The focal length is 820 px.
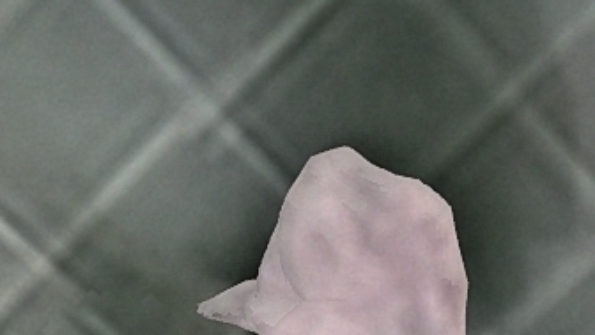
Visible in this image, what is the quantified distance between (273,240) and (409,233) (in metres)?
0.03

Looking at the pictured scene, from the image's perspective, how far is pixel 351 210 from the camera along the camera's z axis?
0.470ft

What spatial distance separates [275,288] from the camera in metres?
0.15

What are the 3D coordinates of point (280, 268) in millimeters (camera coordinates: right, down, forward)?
(-3, 19, 151)

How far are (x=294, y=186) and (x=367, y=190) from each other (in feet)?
0.05

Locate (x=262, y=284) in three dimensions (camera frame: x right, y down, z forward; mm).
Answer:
(-6, 22, 152)

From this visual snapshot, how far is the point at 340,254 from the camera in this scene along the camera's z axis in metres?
0.14

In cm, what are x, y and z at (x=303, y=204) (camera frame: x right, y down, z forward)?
(0.1, 0.7, 14.5)

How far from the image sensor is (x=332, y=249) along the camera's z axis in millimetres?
142

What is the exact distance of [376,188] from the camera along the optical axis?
0.472 feet

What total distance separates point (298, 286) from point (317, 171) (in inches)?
0.83

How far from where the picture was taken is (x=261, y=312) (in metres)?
0.15

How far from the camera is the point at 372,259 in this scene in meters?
0.14

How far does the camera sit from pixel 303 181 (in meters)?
0.15

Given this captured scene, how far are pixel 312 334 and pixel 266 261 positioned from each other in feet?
0.05

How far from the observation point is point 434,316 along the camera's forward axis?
14.1 cm
